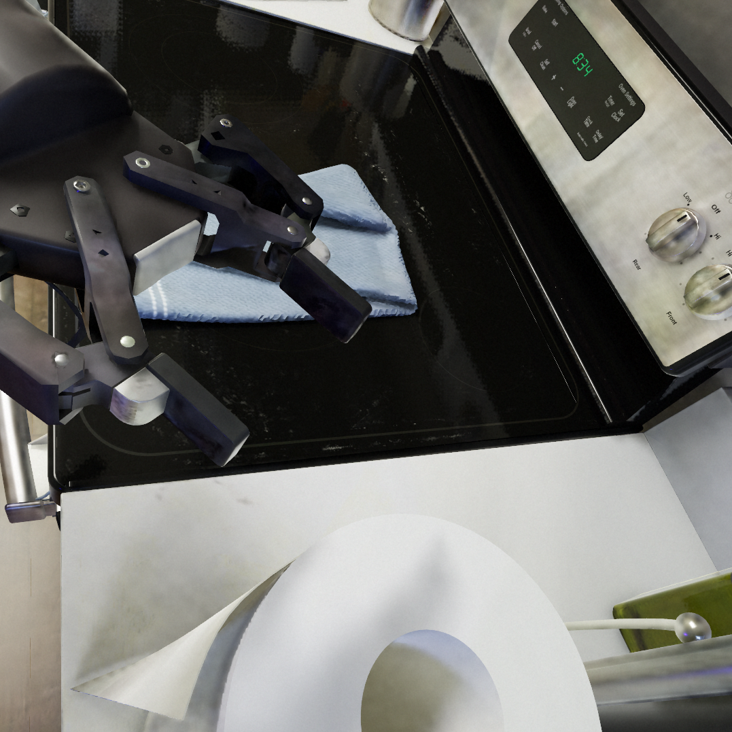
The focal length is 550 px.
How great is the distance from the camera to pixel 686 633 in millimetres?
254

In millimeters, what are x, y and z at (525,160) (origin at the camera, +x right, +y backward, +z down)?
(226, -783, -290)

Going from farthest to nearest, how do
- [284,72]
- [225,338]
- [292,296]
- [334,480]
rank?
[284,72] → [225,338] → [334,480] → [292,296]

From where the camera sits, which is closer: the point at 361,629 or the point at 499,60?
the point at 361,629

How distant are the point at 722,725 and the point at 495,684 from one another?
0.286m

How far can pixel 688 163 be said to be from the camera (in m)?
0.541

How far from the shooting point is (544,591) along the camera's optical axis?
493 mm

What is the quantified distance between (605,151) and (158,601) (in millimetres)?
614

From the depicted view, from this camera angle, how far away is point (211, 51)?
761 mm

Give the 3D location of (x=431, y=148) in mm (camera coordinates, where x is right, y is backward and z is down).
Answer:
(99, -844, -331)

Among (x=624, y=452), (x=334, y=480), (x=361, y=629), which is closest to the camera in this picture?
(x=361, y=629)

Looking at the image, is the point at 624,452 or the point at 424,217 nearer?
the point at 624,452

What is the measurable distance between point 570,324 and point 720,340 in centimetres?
20.4

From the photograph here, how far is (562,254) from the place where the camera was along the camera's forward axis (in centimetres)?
72.4

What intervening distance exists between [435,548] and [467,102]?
890 millimetres

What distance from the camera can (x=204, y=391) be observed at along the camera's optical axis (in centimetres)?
17.1

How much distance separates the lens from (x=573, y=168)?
636 mm

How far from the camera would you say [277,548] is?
0.422 metres

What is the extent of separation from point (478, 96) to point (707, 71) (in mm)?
332

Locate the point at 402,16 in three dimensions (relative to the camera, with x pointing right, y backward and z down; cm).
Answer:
(6.5, -98.9, -61.9)

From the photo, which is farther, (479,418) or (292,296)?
(479,418)

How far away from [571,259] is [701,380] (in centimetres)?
21.6

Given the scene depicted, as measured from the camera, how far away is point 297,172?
0.689 m
